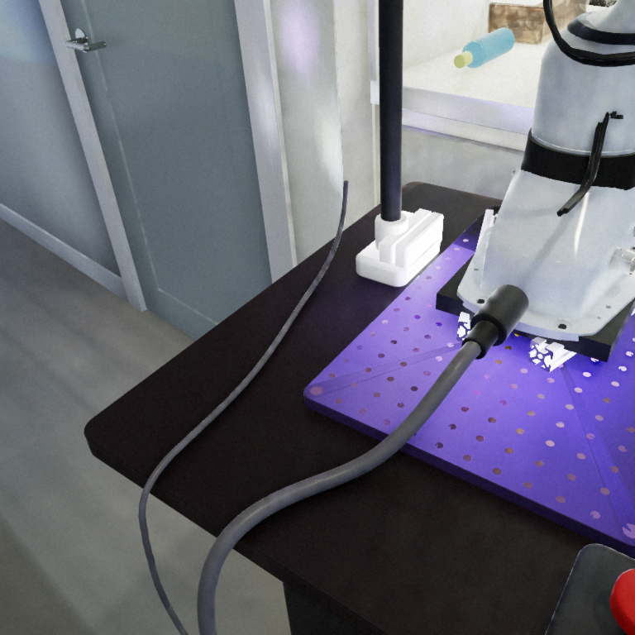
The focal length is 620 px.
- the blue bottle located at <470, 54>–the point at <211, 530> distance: 95.0cm
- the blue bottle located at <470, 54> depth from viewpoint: 110.7cm
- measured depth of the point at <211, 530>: 50.5cm
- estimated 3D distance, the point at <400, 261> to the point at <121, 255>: 157.8cm
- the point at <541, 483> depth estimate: 48.7cm
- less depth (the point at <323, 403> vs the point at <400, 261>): the point at <323, 403>
